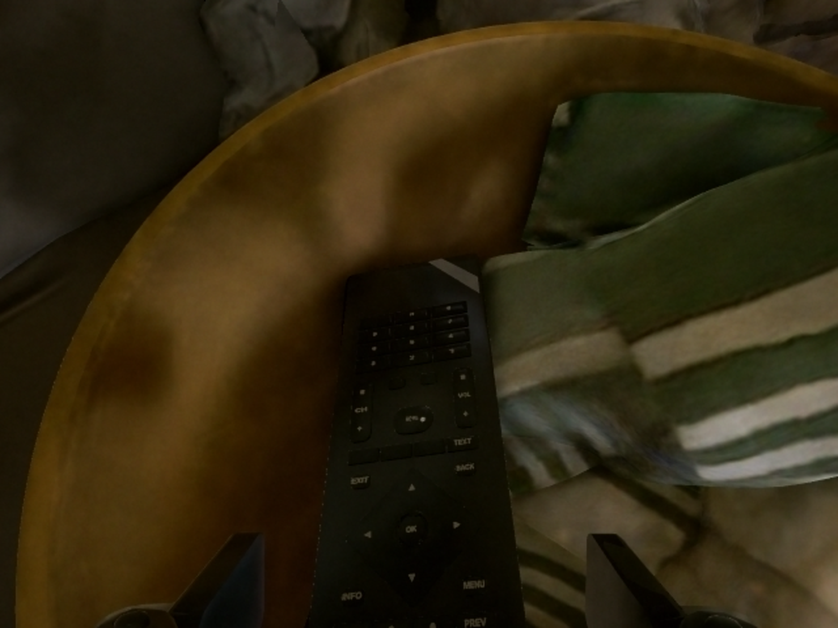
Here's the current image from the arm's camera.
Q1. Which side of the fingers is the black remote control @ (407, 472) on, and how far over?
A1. 0.5cm to the left.

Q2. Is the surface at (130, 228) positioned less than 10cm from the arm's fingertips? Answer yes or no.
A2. No.

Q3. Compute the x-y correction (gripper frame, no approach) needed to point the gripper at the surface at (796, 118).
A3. 12.4cm to the right, 12.6cm up.

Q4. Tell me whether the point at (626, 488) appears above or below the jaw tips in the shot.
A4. Above.

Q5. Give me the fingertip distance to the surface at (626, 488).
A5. 8.8cm.

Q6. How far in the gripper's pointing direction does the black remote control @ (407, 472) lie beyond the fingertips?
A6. 2.7cm.

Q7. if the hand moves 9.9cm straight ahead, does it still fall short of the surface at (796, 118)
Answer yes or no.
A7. No.

